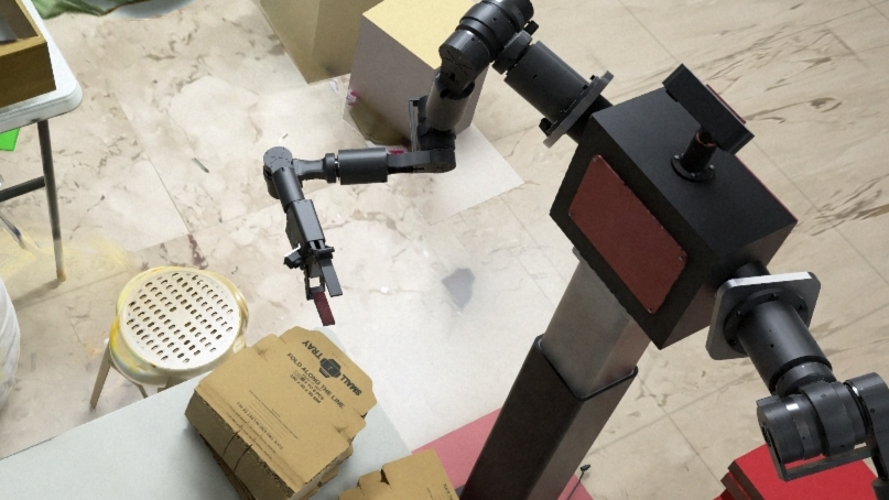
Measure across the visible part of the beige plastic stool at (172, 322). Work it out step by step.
Real size ~ 35.3 cm
Opposite edges: (104, 351), (242, 294)
Apparent size = sqrt((242 - 104)**2 + (351 - 294)**2) = 149 px
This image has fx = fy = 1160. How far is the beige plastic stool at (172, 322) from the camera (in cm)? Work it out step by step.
Distance from the camera = focal length * real size / apparent size = 1160 * 35.3 / 149 = 274.8 cm
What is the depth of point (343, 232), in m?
3.357
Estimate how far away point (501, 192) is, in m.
3.525
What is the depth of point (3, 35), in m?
2.651
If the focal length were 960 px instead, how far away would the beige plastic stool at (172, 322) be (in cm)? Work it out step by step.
Distance from the camera = focal length * real size / apparent size = 960 * 35.3 / 149 = 227.4 cm
